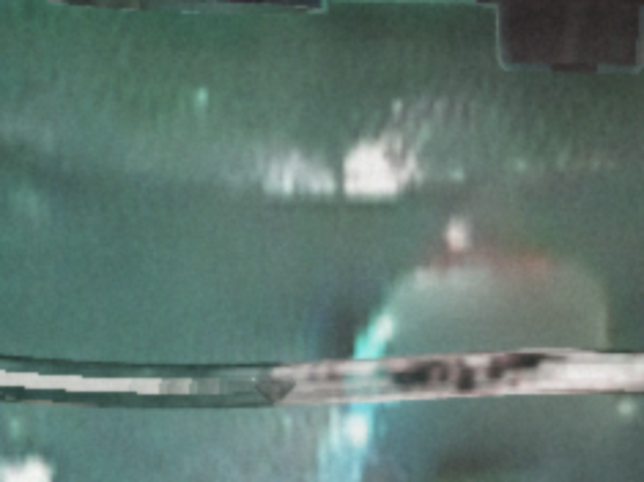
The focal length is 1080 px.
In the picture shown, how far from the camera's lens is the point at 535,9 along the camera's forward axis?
120 mm

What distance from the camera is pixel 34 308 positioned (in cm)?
19.1

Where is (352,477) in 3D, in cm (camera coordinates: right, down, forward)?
(0.6, 3.9, 18.5)

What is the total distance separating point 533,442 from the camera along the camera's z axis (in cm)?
17.8

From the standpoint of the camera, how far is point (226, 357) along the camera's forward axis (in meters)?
0.186

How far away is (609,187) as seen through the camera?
169 mm

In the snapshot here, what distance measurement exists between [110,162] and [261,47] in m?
0.030

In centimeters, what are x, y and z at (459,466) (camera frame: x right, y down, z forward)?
(2.3, 3.7, 18.1)

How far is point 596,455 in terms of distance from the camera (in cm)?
17.7

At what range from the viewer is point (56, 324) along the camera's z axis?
0.625 feet

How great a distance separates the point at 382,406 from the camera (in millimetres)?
182

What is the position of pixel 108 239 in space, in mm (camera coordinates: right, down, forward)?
(-33, -1, 187)

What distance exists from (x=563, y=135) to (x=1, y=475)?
0.107 m

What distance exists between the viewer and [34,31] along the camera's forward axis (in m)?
0.183
